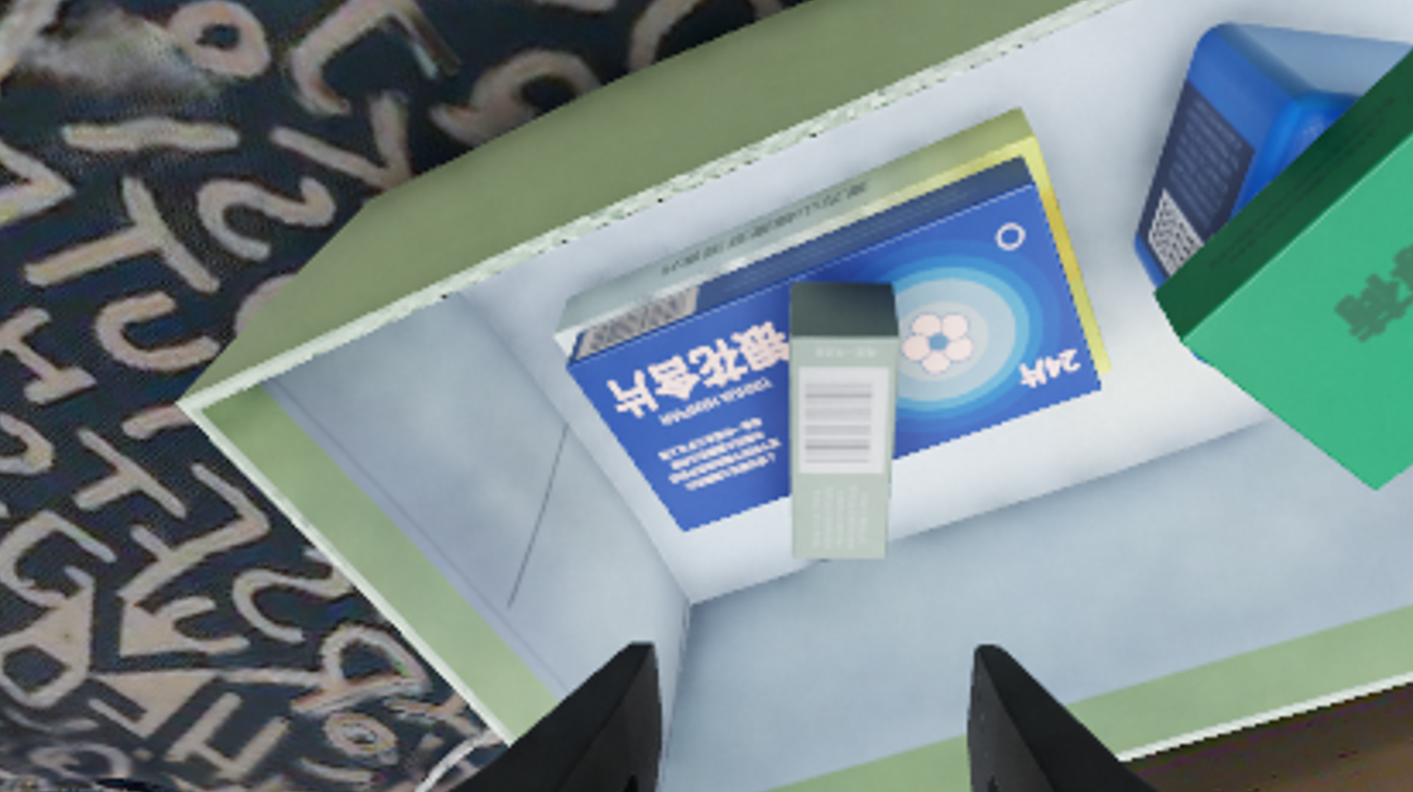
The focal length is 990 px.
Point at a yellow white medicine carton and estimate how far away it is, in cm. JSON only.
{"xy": [910, 169], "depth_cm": 21.9}
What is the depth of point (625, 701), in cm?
9.6
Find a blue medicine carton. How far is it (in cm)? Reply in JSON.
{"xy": [660, 372], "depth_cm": 22.1}
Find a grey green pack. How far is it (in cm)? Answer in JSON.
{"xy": [859, 334], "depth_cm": 19.1}
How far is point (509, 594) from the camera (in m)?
0.217
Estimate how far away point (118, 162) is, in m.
0.228
